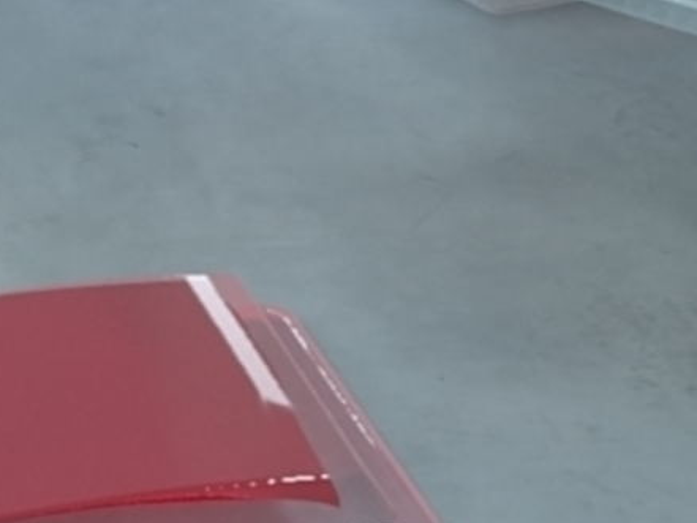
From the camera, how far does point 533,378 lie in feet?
2.712

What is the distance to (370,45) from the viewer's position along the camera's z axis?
1088 mm

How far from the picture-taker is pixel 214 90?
1036 mm

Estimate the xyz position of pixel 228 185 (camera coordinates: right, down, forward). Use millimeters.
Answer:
(-43, -27, 953)

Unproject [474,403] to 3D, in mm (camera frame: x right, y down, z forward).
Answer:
(39, 44, 810)

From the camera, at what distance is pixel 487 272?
89.5cm

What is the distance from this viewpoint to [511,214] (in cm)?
93.9

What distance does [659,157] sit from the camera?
0.991 metres

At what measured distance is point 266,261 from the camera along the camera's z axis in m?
0.897

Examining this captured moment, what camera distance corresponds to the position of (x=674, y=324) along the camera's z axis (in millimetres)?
864

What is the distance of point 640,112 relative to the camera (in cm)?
103.1
